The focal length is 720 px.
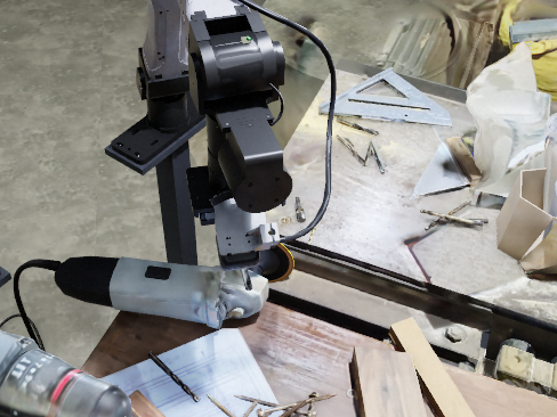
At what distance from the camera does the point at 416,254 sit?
1.03 metres

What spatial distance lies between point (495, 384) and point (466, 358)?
120 millimetres

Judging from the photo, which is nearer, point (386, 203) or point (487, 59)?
point (386, 203)

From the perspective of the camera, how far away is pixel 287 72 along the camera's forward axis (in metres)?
1.56

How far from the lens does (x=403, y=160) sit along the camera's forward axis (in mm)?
1168

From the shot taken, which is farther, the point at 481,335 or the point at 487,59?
the point at 487,59

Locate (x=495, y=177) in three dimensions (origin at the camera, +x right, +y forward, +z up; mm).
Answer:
(319, 1054, 46)

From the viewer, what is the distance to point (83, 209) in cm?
221.3

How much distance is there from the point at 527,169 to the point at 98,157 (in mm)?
1633

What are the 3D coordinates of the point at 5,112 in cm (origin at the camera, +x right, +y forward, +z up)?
(-93.5, 250.1, 33.1)

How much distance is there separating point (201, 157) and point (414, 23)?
94.1cm

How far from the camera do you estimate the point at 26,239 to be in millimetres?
2125

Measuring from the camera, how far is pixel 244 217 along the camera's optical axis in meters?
0.75

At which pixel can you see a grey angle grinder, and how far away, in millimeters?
(85, 280), 901 millimeters

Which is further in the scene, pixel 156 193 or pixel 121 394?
pixel 156 193

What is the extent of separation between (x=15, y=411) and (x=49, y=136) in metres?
2.03

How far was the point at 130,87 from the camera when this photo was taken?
2.61 meters

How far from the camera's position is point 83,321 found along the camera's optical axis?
1942 mm
